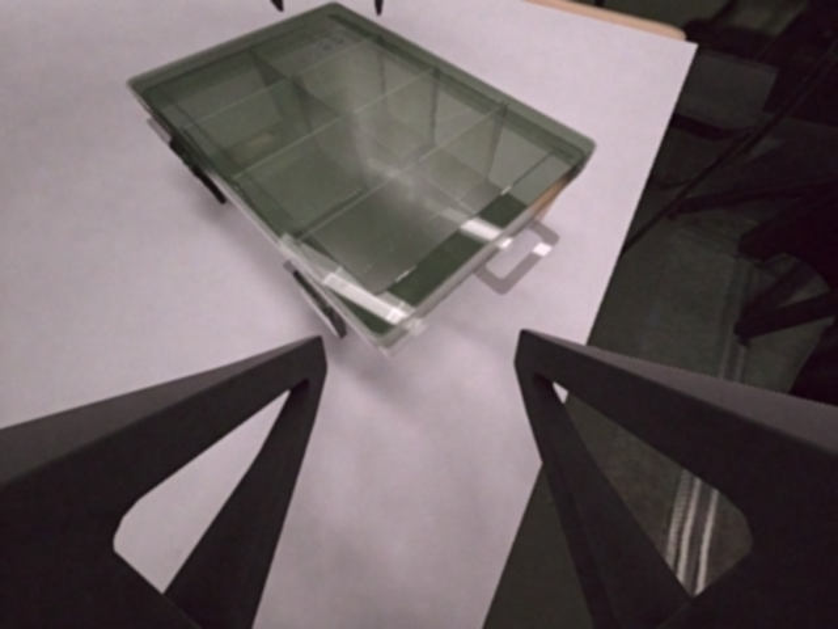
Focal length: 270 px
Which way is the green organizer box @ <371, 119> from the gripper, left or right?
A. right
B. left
B
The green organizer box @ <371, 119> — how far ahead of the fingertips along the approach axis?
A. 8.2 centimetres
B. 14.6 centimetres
A
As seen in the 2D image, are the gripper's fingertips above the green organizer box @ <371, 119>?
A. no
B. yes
A
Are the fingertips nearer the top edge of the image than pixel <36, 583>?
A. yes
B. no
A
